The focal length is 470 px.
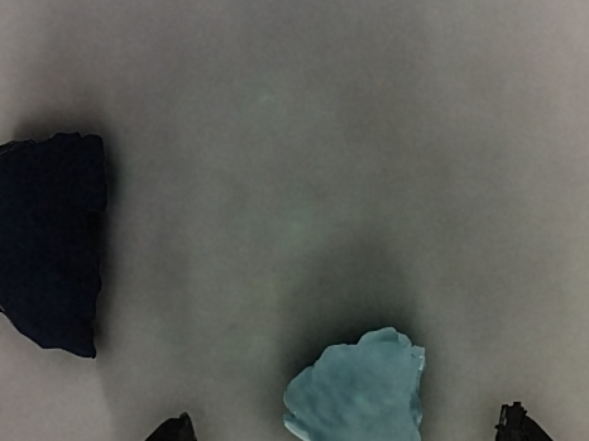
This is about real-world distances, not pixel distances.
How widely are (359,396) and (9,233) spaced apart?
87mm

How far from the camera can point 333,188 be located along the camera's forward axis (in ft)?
0.338

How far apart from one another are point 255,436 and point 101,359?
4.5cm

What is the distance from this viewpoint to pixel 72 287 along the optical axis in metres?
0.104

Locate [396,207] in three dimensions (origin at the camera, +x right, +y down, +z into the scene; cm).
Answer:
(2.2, -0.3, 10.2)

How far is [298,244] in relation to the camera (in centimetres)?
10.5

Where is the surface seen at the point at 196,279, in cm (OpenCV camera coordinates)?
(-2.3, 1.4, 10.9)

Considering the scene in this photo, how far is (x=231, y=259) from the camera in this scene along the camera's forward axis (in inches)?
4.22

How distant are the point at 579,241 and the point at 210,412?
0.101 m

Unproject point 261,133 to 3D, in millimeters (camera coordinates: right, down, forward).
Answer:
(-8, -19, 103)

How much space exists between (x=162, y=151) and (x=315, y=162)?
36mm

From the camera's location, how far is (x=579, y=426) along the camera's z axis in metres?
0.103

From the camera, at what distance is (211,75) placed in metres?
0.103

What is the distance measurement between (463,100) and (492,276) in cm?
4.1

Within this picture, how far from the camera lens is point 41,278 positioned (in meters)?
0.101

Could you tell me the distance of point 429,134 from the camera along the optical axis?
9.9cm

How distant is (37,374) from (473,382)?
0.388 feet

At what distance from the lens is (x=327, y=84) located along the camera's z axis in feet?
0.330
